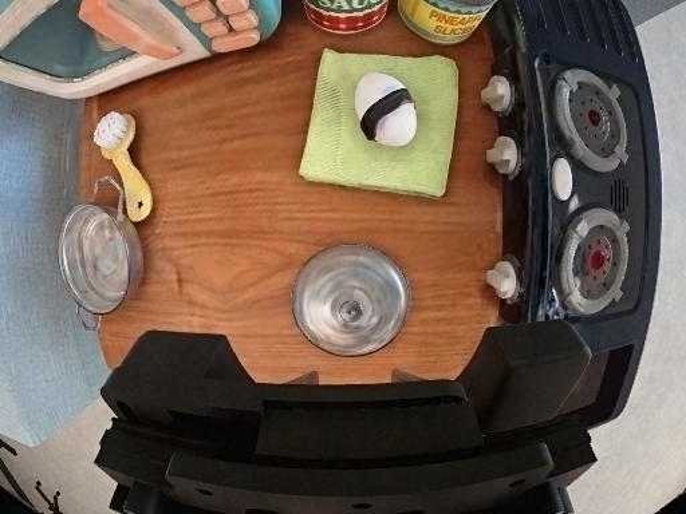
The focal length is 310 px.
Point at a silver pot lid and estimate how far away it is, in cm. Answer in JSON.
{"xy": [359, 303], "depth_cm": 22.3}
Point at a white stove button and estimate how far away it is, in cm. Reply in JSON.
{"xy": [559, 173], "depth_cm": 17.6}
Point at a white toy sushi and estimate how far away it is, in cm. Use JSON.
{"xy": [383, 107], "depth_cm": 17.3}
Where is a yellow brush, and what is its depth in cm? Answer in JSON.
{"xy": [119, 126], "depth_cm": 19.5}
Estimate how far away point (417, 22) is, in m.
0.184
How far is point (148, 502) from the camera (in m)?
0.030
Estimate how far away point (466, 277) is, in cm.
23.4
